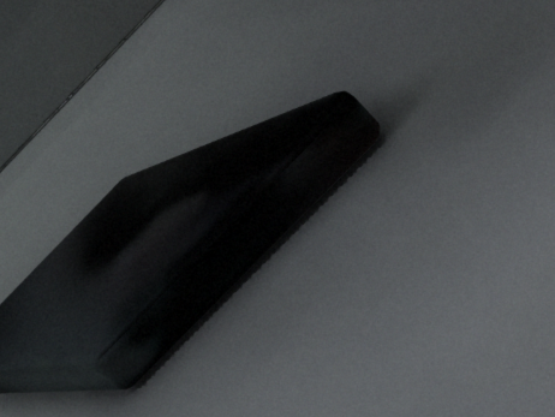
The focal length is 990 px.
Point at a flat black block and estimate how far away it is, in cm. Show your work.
Location: (161, 244)
Edges: (18, 392), (304, 104)
Span in the image = √((304 - 18)² + (392 - 104)²) = 406 px
Actual span ≈ 12.4 cm
Distance from the camera = focal length × actual span / span in the image = 990 × 12.4 / 406 = 30.2 cm
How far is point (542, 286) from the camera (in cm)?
20.7
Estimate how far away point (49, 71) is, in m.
0.436
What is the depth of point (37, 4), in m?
0.424
